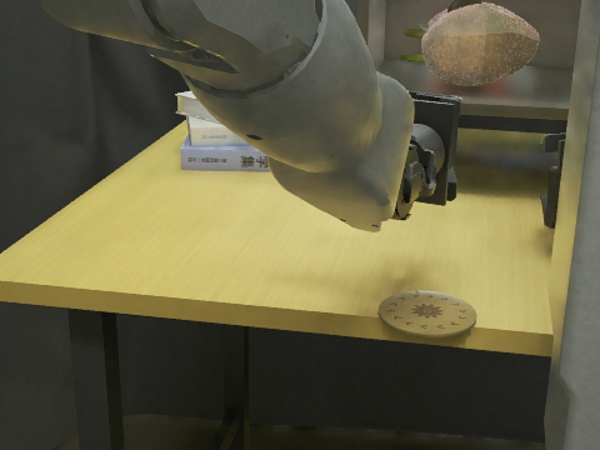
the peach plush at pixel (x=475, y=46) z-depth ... 123.6 centimetres
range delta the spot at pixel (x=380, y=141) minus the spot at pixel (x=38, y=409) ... -122.5 centimetres
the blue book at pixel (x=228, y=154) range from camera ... 135.0 centimetres
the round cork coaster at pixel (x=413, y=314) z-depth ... 90.6 centimetres
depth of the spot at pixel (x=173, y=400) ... 209.8 centimetres
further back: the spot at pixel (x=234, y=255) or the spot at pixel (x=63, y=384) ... the spot at pixel (x=63, y=384)
